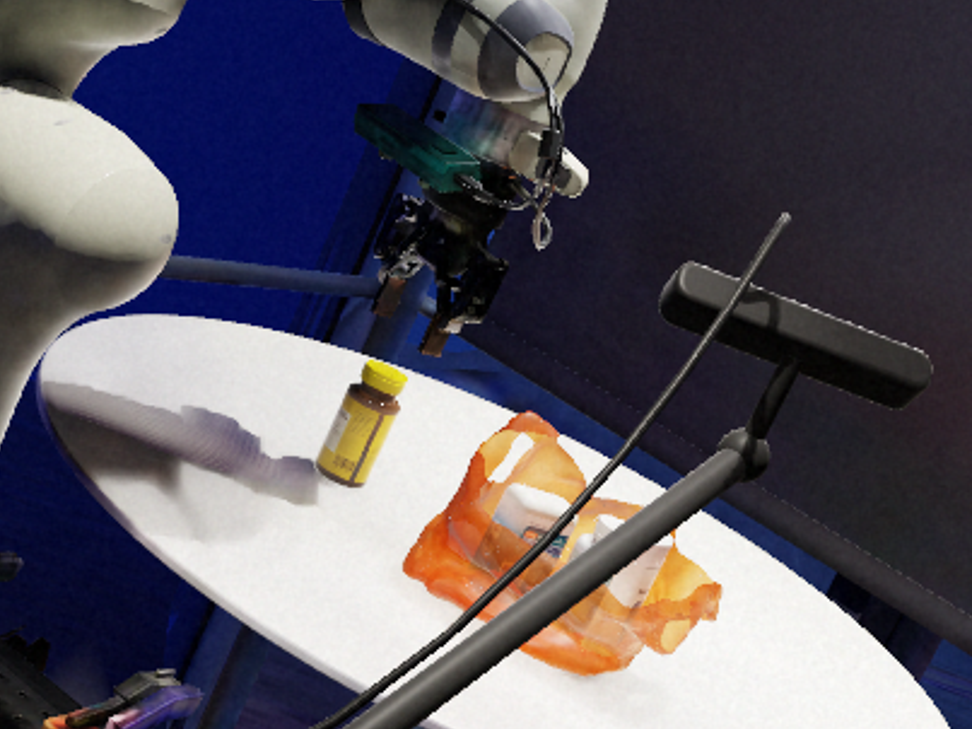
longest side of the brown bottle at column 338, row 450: 0.3 ft.
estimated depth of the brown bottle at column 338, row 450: 6.0 ft.
